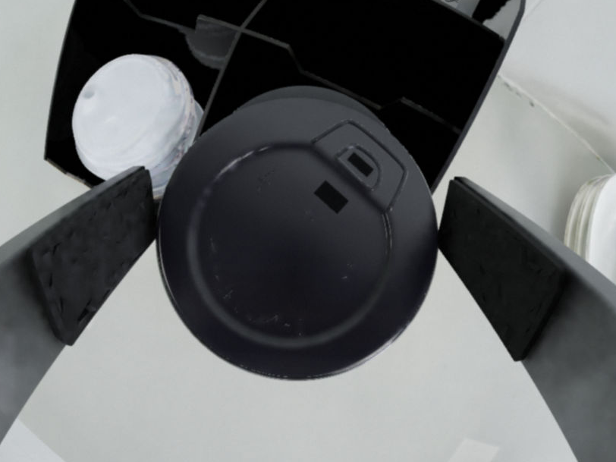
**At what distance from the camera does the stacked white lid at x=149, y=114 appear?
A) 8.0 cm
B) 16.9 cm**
B

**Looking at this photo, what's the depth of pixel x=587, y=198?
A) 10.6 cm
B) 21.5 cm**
B

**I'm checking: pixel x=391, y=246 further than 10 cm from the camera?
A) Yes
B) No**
B

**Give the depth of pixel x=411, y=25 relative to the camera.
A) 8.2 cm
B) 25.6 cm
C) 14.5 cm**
C

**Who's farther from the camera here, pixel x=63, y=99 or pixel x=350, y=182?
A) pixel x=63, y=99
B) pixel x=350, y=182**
A

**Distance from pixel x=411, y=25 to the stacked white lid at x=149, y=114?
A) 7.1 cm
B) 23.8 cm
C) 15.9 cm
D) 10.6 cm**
C

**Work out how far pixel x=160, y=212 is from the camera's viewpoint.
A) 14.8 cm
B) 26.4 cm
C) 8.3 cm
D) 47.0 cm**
C

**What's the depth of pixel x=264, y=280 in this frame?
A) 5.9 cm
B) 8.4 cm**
B

